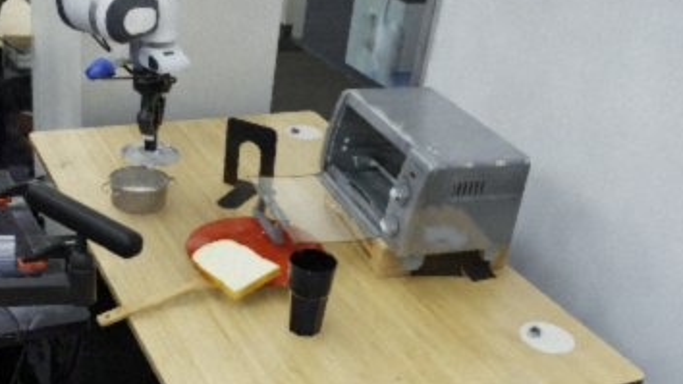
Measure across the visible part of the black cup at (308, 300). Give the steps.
True size ≈ 14.1 cm
Edge pixels: (305, 335), (314, 249)
Size in the image = √((314 − 305)² + (335 − 249)²) = 86 px
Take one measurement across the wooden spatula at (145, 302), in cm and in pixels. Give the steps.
True size ≈ 20.2 cm
Edge pixels: (96, 320), (208, 281)
Size in the image = √((208 − 96)² + (320 − 281)²) = 119 px
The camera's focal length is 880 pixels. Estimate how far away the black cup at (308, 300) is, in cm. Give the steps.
Distance from the camera = focal length × true size ÷ size in the image = 880 × 14.1 ÷ 86 = 144.3 cm
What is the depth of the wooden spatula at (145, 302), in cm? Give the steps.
Distance from the camera = focal length × true size ÷ size in the image = 880 × 20.2 ÷ 119 = 149.4 cm
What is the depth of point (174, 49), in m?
1.629
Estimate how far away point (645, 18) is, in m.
1.595
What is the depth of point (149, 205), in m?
1.736
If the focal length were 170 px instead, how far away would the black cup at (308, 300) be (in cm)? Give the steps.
Distance from the camera = focal length × true size ÷ size in the image = 170 × 14.1 ÷ 86 = 27.9 cm
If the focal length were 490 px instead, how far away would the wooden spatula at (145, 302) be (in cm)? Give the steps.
Distance from the camera = focal length × true size ÷ size in the image = 490 × 20.2 ÷ 119 = 83.2 cm
